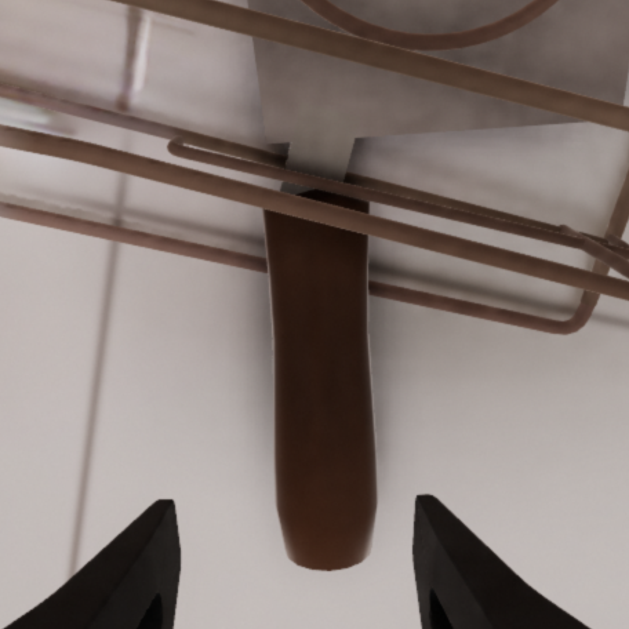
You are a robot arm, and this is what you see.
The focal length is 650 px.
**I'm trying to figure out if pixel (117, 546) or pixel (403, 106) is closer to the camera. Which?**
Pixel (117, 546)

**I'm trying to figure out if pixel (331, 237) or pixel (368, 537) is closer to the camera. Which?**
Pixel (331, 237)

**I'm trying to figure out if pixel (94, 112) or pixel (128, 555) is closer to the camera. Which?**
Pixel (128, 555)

